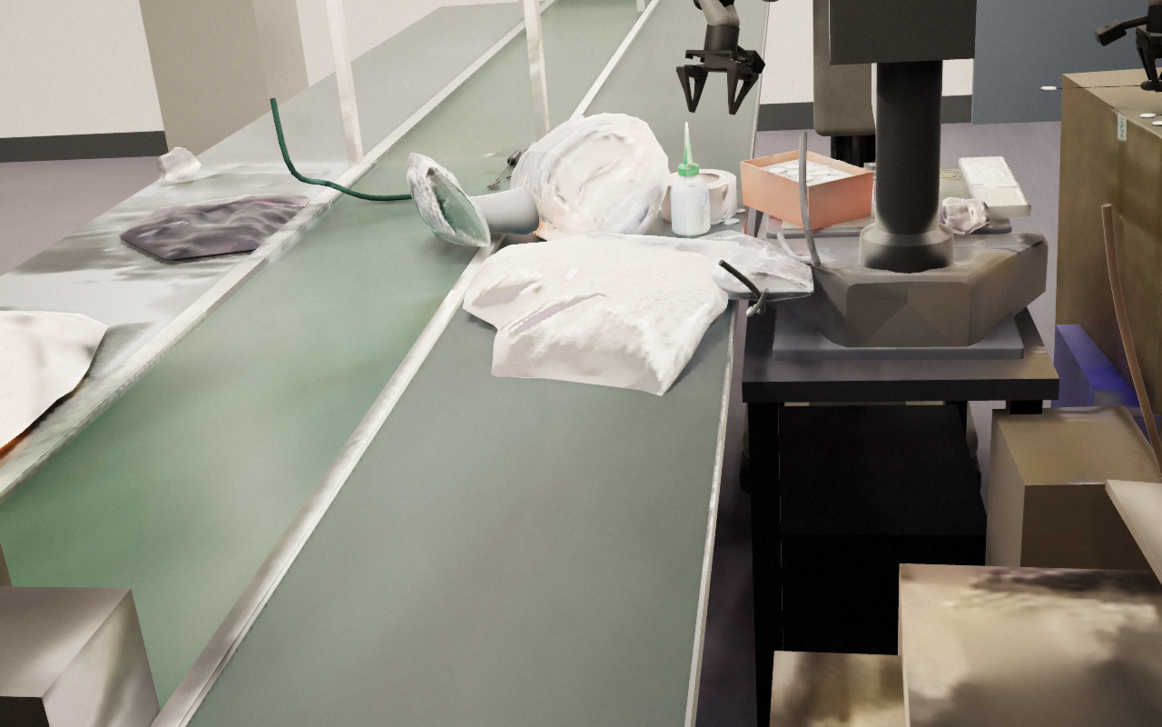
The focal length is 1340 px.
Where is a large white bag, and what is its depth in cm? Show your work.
Pixel: (548, 183)
Edge pixels: (409, 189), (668, 170)
Size in the image = sqrt((668 - 409)^2 + (189 - 170)^2) = 260 px
Physical size: about 41.6 cm
Distance from the camera = focal length * physical size / size in the image = 1340 * 41.6 / 260 = 214.4 cm
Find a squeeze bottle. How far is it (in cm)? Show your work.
Pixel: (692, 198)
Edge pixels: (688, 176), (691, 235)
Size in the image = sqrt((691 - 688)^2 + (235 - 176)^2) = 59 px
Physical size: about 9.4 cm
Distance from the camera = focal length * physical size / size in the image = 1340 * 9.4 / 59 = 213.5 cm
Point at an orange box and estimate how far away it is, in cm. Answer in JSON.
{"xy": [840, 194], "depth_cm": 202.8}
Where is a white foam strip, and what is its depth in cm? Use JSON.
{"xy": [985, 173], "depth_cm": 217.9}
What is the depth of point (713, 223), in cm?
220.4
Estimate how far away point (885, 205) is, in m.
1.762
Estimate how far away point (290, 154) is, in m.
2.928
